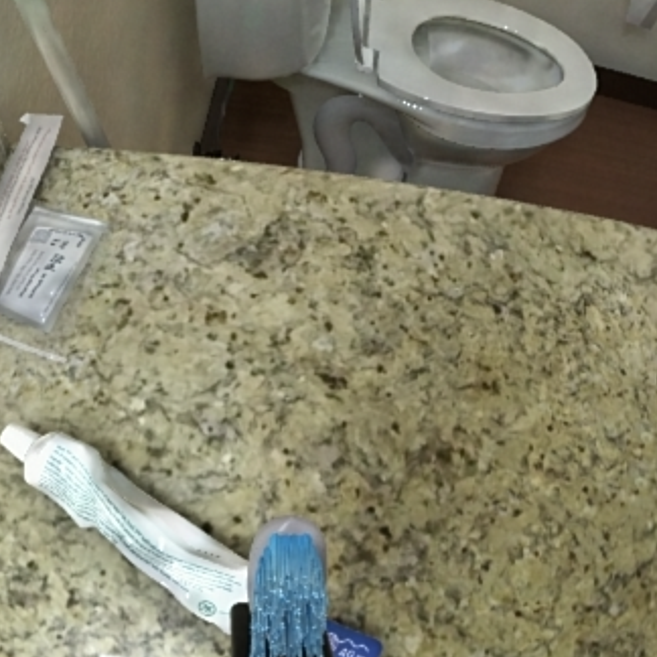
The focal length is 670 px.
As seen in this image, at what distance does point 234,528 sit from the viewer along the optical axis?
35.5 centimetres

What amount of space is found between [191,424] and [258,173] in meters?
0.185

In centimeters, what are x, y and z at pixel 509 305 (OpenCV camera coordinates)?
(12.0, -1.5, 43.4)

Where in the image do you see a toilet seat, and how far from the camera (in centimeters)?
[392,69], 107.9 centimeters

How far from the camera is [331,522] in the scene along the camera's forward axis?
363 mm

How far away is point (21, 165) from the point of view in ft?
1.430

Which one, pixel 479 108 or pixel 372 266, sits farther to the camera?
pixel 479 108

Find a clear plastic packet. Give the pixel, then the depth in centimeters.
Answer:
(45,299), 39.4 centimeters

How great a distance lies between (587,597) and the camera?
1.175ft

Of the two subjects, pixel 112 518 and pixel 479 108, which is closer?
pixel 112 518

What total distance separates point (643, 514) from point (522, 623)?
10.7cm

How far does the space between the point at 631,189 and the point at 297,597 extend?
174.6cm

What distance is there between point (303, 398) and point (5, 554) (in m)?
0.196

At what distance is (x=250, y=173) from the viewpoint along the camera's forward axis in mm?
457

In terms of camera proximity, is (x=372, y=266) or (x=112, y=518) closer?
(x=112, y=518)

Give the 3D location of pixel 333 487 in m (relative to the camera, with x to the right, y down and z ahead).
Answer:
(0.004, 0.089, 0.371)

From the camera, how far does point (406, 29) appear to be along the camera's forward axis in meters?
1.145

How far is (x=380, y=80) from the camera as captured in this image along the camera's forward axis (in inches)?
42.19

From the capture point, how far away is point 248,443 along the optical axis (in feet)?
1.237
